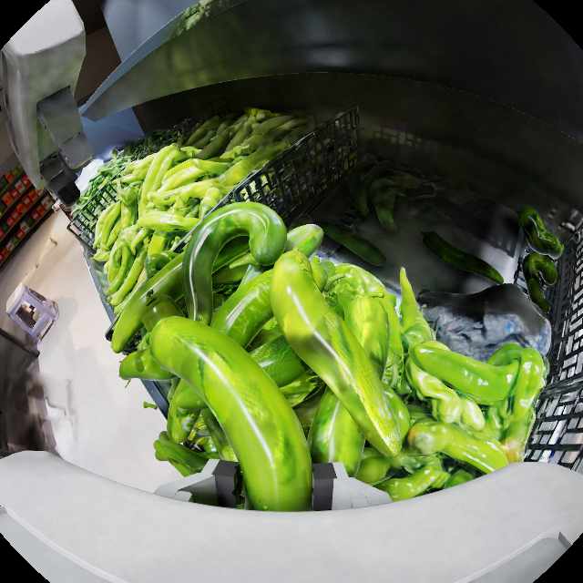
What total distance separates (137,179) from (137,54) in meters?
0.321

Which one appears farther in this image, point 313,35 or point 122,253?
point 122,253

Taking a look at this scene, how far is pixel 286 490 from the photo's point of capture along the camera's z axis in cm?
8.2

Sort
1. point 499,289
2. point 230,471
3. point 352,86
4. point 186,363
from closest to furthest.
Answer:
point 230,471 < point 186,363 < point 499,289 < point 352,86

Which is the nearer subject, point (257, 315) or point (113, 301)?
point (257, 315)

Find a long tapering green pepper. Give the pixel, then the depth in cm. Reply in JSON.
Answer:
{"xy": [359, 381], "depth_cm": 14.1}

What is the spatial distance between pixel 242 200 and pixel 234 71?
21.7 centimetres

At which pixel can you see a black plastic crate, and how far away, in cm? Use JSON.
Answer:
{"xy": [338, 202], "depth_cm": 56.5}

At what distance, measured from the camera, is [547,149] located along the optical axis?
281 mm

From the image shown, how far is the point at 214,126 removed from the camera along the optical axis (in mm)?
764

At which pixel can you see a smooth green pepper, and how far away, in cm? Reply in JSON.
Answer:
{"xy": [212, 364], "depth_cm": 11.3}

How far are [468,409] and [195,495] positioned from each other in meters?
0.281

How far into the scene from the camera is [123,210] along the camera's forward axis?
0.593 meters

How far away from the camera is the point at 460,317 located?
332 millimetres

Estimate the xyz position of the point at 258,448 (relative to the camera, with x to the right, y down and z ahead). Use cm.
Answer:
(-1.3, 6.3, 9.1)

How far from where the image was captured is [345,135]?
1.627 ft

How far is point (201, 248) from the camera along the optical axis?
238 millimetres

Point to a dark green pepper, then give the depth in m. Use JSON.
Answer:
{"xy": [379, 169], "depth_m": 0.527}

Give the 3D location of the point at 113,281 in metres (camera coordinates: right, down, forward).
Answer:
(-0.426, -0.025, 0.523)

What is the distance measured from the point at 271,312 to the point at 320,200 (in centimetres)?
41.6

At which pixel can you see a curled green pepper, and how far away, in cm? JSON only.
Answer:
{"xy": [529, 268], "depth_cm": 33.8}

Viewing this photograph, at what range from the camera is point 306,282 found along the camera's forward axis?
0.569 ft
